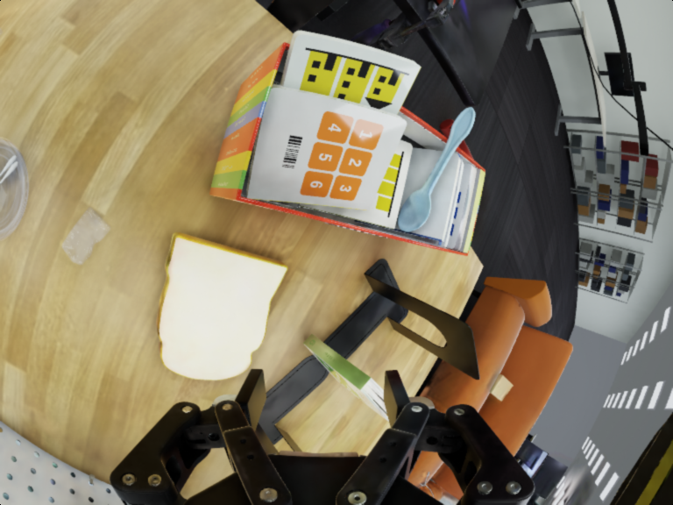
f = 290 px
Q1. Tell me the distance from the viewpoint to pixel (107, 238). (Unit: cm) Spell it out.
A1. Nineteen centimetres

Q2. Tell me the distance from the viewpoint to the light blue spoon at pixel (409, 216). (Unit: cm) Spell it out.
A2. Twenty-eight centimetres

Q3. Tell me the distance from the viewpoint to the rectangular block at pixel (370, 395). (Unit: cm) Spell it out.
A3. Twenty-four centimetres

